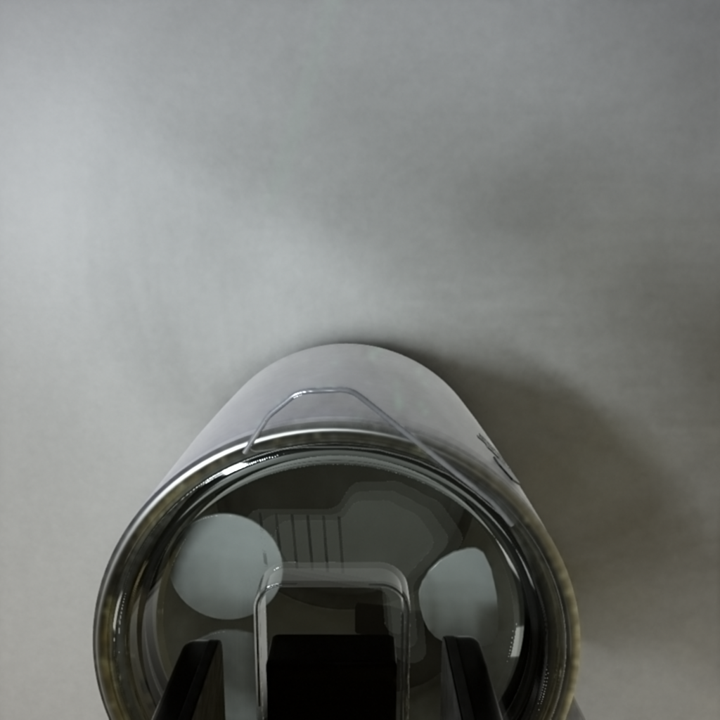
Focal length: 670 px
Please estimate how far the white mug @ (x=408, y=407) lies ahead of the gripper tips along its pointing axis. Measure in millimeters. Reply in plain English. Projected onto the approach axis, the distance from the fingertips to the white mug @ (x=408, y=407) comes to 16 millimetres.
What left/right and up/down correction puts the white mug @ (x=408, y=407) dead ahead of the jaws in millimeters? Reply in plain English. For the TCP to aim directly at the white mug @ (x=408, y=407), the required in-plane correction is 14 millimetres to the right and 47 millimetres up.
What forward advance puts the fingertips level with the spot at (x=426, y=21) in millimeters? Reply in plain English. The forward distance from the fingertips along the tool axis to the spot at (x=426, y=21) is 93 millimetres.
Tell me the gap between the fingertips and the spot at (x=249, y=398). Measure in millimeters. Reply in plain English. From the end effector fingertips to the spot at (x=249, y=398) it is 59 millimetres.
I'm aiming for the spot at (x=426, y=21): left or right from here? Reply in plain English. In the photo, the spot at (x=426, y=21) is found to the right of the gripper.
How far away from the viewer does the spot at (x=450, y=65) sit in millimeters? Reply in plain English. Measured from the camera, the spot at (x=450, y=65) is 191 millimetres away.
